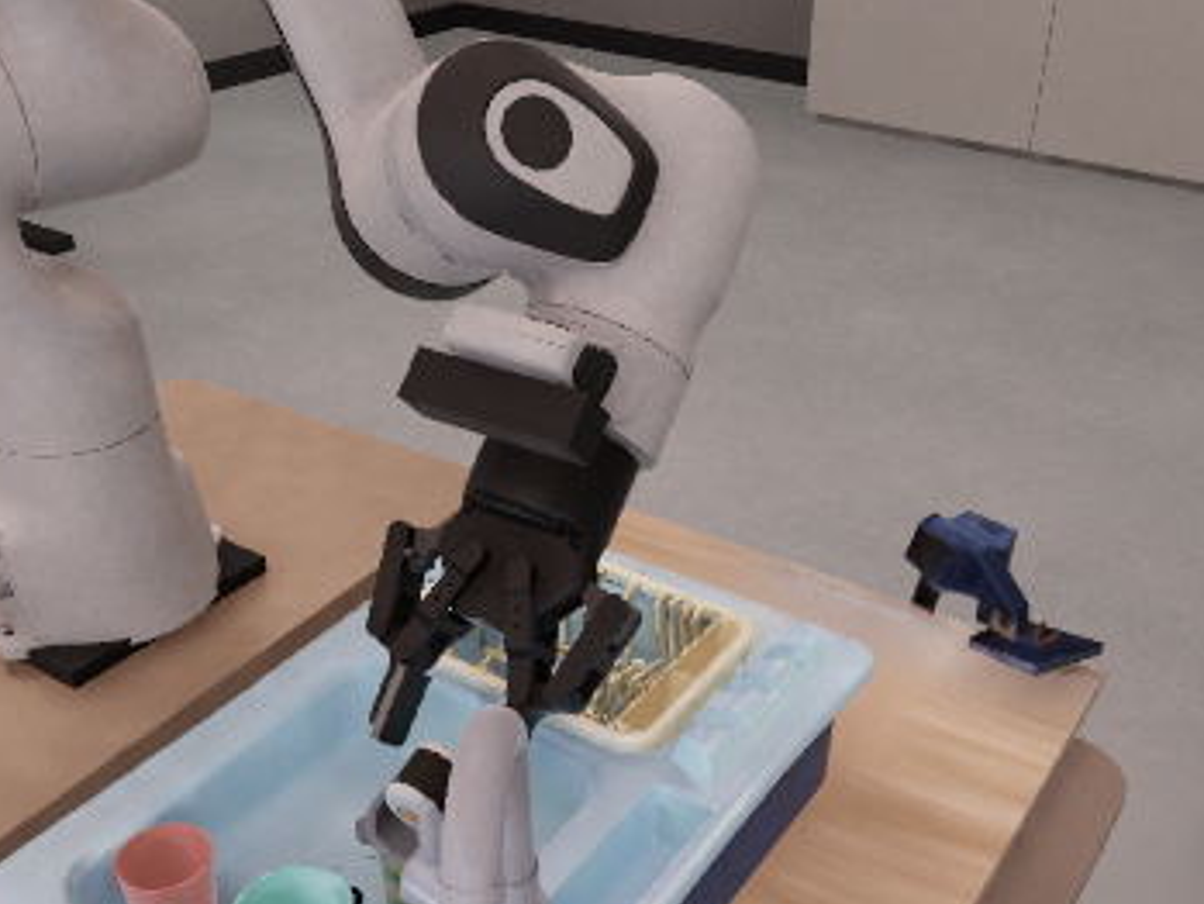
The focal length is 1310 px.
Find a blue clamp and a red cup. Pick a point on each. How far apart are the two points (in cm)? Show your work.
Blue clamp: pixel (953, 564), depth ≈ 86.3 cm
Red cup: pixel (184, 853), depth ≈ 63.0 cm
Difference across the image ≈ 44.4 cm
Depth difference = 86.3 - 63.0 = 23.3 cm
Distance = √(difference across the image² + depth difference²) = √(44.4² + 23.3²) = 50.1 cm
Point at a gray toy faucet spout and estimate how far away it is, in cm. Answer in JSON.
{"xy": [481, 778], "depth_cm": 41.1}
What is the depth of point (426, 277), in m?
0.662
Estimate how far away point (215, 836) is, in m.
0.673
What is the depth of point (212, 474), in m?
1.105
